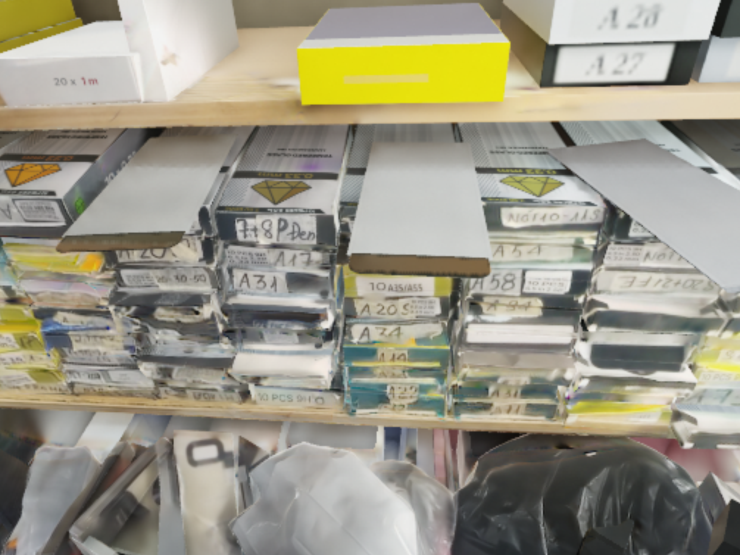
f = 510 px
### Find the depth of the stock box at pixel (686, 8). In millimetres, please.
It's 310 millimeters away.

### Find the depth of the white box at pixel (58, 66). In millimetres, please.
It's 339 millimeters away.

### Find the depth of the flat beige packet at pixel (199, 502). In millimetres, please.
It's 658 millimeters away.

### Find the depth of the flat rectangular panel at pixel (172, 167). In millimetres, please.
It's 430 millimeters away.

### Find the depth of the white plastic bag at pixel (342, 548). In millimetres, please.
It's 563 millimeters away.

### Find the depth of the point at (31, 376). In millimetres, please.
It's 547 millimeters away.

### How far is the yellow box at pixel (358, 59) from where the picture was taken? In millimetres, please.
317 millimeters.

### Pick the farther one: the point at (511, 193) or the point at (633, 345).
The point at (633, 345) is more distant.

